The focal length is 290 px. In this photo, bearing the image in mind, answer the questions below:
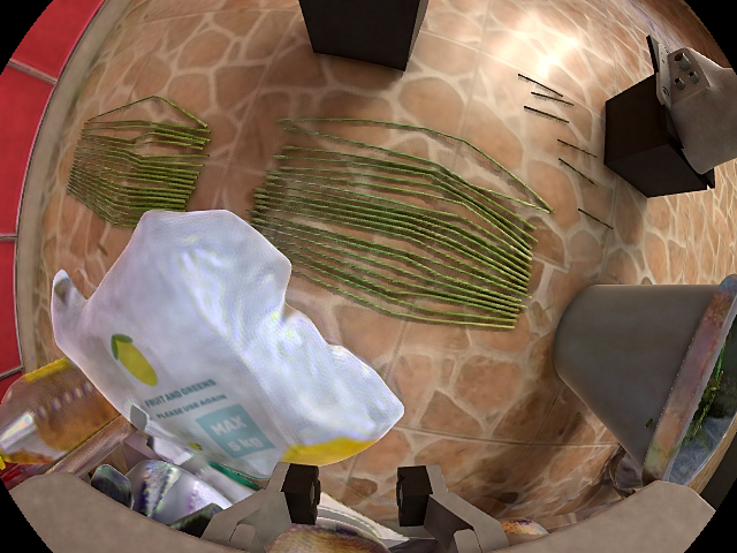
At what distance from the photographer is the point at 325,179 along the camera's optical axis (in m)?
0.35

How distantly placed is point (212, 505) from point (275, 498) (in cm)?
21.1

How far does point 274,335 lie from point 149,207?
31.0cm

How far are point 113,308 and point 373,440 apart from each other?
1.045 feet

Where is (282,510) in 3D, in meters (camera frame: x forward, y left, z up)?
(0.068, 0.027, -0.075)

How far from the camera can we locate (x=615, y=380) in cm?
21.9

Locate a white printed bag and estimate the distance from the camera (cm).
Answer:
(171, 360), 21.9 cm

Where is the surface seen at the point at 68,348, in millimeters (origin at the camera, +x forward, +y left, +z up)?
(248, 437, -105)

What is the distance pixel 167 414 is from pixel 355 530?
27.7cm

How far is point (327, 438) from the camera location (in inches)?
9.83

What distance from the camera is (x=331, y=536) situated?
0.25 metres

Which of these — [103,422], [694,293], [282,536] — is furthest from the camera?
[103,422]

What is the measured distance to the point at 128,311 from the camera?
214 mm

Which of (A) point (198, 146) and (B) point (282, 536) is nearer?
(B) point (282, 536)

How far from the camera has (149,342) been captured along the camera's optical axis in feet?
0.70

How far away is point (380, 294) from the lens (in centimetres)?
36.8

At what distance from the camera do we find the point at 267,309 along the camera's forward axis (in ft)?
0.93

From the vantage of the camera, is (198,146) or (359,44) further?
(198,146)
